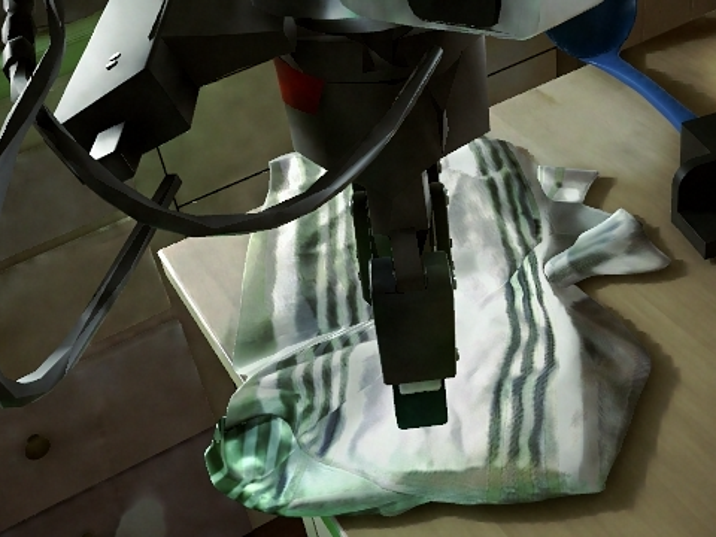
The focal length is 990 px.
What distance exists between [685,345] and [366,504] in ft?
0.678

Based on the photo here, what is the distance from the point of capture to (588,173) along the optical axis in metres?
0.688

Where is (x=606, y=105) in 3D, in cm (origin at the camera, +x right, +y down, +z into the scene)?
(19.0, -12.5, 75.8)

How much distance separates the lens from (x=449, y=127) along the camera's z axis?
335 millimetres

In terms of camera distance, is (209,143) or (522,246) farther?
(209,143)

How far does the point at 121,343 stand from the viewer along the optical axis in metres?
1.273

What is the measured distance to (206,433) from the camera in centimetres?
142.7

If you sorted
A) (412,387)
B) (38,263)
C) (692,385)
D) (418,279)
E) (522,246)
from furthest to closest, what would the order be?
(38,263) > (522,246) > (692,385) > (412,387) > (418,279)

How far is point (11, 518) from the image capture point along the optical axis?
1.322 metres

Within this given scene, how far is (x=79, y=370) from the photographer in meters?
1.247

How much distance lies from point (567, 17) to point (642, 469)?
0.306m

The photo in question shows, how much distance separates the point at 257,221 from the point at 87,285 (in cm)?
100.9

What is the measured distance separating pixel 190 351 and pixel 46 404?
0.635 feet

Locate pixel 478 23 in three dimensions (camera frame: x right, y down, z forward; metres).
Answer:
(0.033, -0.067, 0.271)

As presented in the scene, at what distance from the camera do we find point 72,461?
132.1 centimetres

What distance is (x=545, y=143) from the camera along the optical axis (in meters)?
0.731

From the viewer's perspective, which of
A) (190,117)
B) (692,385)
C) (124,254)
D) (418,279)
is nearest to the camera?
(124,254)

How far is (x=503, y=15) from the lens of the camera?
266 millimetres

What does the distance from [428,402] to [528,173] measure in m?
0.328

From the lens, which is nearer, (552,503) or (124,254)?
(124,254)

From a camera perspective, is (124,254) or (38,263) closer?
(124,254)

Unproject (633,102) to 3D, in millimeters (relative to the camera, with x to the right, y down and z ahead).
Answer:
(210, -127, 756)

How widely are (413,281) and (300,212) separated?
0.096 m
